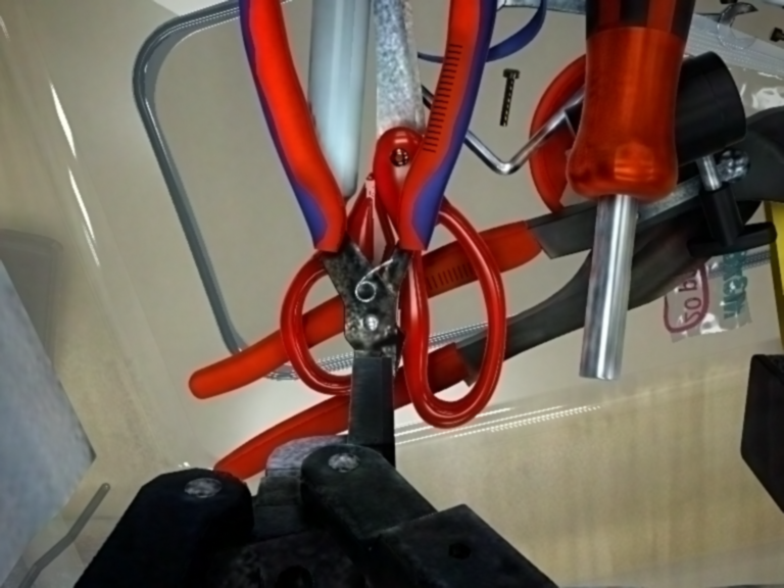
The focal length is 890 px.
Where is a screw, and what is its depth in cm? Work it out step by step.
Location: (508, 74)
Edges: (501, 125), (512, 68)
Size in the image = √((512 − 501)² + (125 − 68)²) = 58 px
True size ≈ 1.8 cm
Distance from the camera = focal length × true size / size in the image = 890 × 1.8 / 58 = 27.6 cm
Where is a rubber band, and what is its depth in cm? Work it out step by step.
Location: (527, 37)
Edges: (493, 61), (546, 11)
Size in the image = √((546 − 493)² + (61 − 11)²) = 73 px
True size ≈ 2.1 cm
Distance from the camera = focal length × true size / size in the image = 890 × 2.1 / 73 = 25.6 cm
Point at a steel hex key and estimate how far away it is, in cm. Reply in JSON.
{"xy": [533, 142], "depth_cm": 28.0}
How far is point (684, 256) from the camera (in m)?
0.289
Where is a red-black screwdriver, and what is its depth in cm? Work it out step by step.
Location: (615, 159)
Edges: (567, 181), (671, 192)
Size in the image = √((671 − 567)² + (192 − 181)²) = 105 px
True size ≈ 2.7 cm
Distance from the camera = focal length × true size / size in the image = 890 × 2.7 / 105 = 22.9 cm
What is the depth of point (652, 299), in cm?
29.5
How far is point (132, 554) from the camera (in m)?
0.101
